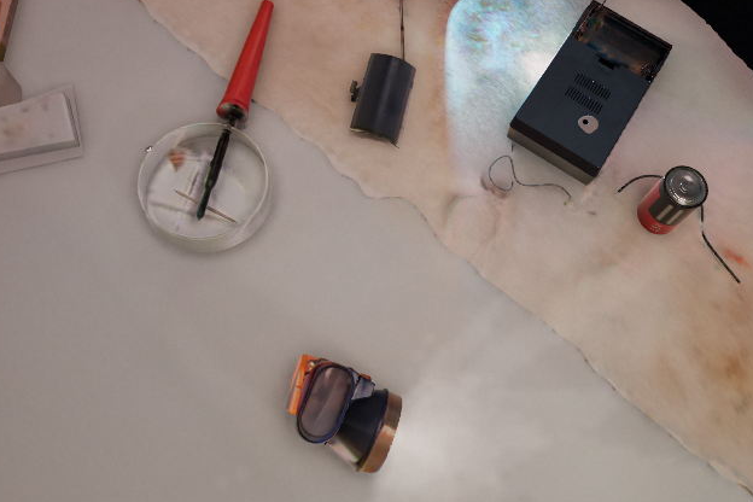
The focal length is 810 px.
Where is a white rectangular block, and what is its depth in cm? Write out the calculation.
Pixel: (6, 134)
Edge pixels: (22, 101), (36, 166)
Span in the image = √((36 − 22)² + (166 − 101)²) = 66 px
True span ≈ 4.7 cm
Distance from the camera = focal length × true span / span in the image = 810 × 4.7 / 66 = 57.7 cm
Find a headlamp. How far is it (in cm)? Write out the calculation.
Pixel: (357, 432)
Edge pixels: (289, 389), (393, 438)
Span in the image = √((393 − 289)² + (438 − 389)²) = 115 px
True span ≈ 6.9 cm
Distance from the camera = focal length × true span / span in the image = 810 × 6.9 / 115 = 48.6 cm
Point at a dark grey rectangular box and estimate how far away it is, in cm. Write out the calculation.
Pixel: (589, 103)
Edge pixels: (547, 66), (632, 117)
Span in the image = √((632 − 547)² + (117 − 66)²) = 99 px
True span ≈ 7.3 cm
Distance from the camera = focal length × true span / span in the image = 810 × 7.3 / 99 = 59.7 cm
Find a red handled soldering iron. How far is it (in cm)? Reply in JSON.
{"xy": [254, 50], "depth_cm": 60.5}
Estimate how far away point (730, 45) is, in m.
1.23
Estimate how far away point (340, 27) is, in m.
0.64
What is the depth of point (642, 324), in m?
0.57
